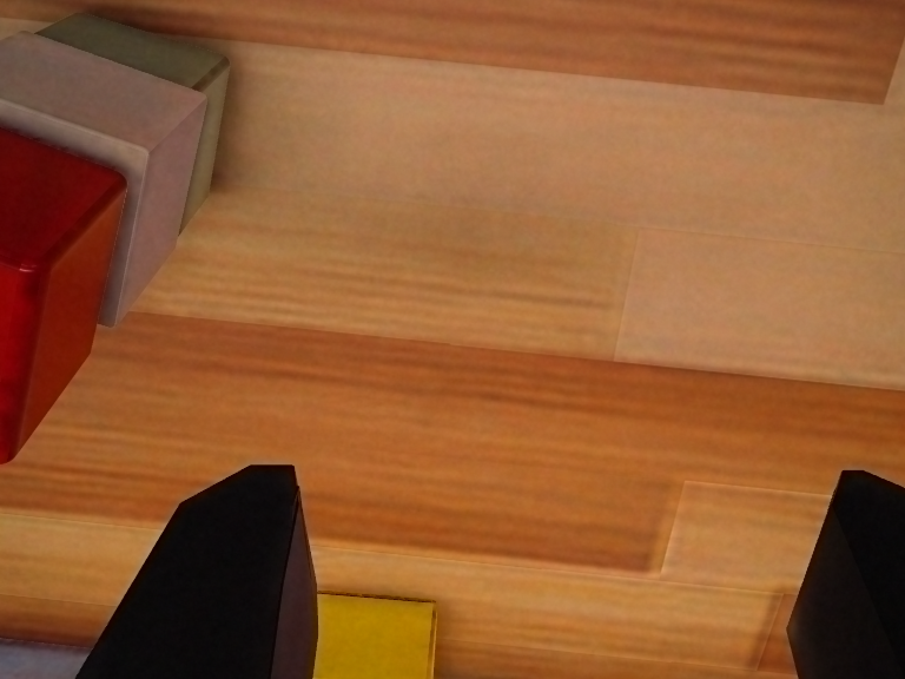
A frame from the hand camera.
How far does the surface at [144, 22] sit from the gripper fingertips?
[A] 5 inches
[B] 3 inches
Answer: A
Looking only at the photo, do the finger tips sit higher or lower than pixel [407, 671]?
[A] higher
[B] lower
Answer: A
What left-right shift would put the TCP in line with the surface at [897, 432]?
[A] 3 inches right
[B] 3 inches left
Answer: A
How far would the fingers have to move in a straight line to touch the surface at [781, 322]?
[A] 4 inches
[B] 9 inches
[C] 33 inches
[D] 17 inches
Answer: A
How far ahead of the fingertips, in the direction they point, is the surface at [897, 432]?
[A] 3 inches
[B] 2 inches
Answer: A
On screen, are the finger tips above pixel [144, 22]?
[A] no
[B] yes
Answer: A
